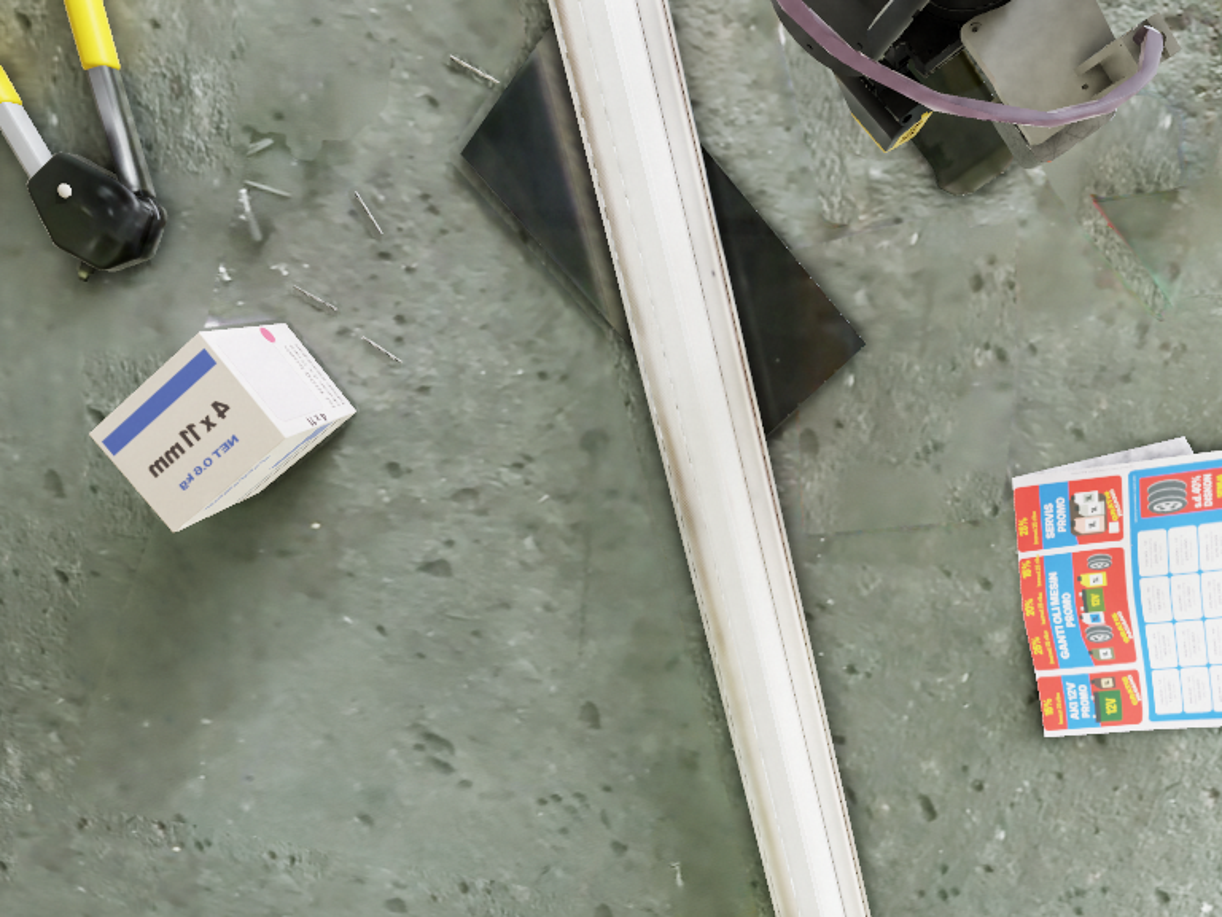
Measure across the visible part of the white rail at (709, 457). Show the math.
True span: about 7.7 cm
Edges: (665, 469), (766, 444)
Span in pixels = sqrt((766 - 665)^2 + (469 - 444)^2) = 104 px
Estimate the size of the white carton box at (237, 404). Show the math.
True span: about 15.4 cm
Edges: (136, 489), (305, 349)
Span in pixels = sqrt((305 - 136)^2 + (489 - 349)^2) = 219 px
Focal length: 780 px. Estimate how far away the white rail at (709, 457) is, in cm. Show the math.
Distance from the camera = focal length * true span / span in pixels = 780 * 7.7 / 104 = 57.8 cm
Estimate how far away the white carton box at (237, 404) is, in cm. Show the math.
Distance from the camera = focal length * true span / span in pixels = 780 * 15.4 / 219 = 54.8 cm
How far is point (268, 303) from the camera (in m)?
0.61
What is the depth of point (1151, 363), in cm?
54.8
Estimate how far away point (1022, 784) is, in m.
0.63
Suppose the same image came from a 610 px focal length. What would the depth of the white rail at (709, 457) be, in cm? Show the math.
Distance from the camera = focal length * true span / span in pixels = 610 * 7.7 / 104 = 45.2 cm
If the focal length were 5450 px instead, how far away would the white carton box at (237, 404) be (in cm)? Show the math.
Distance from the camera = focal length * true span / span in pixels = 5450 * 15.4 / 219 = 383.2 cm
